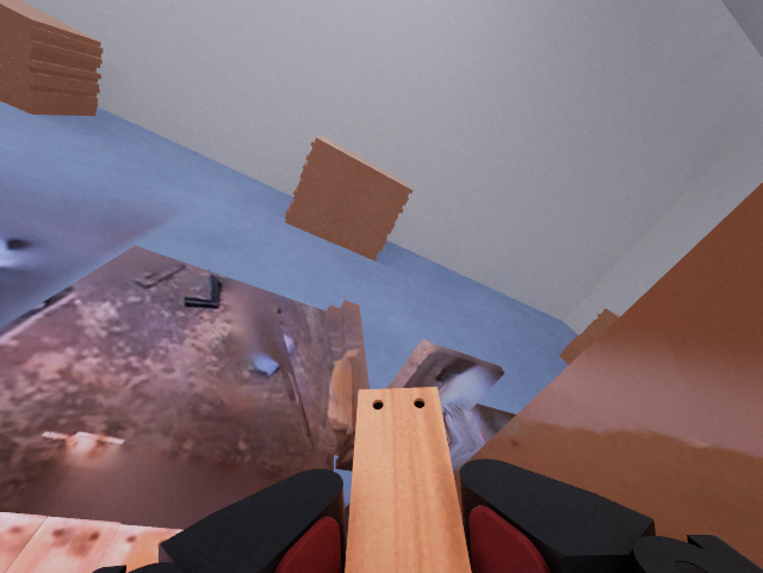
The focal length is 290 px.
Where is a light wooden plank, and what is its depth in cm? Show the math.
Location: (404, 467)
Opposite edges: (351, 479), (454, 479)
Size in pixels = 454 − 351 = 103 px
True size ≈ 4.2 cm
Depth = focal length × true size ÷ size in pixels = 290 × 4.2 ÷ 103 = 11.8 cm
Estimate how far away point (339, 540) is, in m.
0.098
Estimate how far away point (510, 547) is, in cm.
8.5
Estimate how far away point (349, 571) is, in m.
0.096
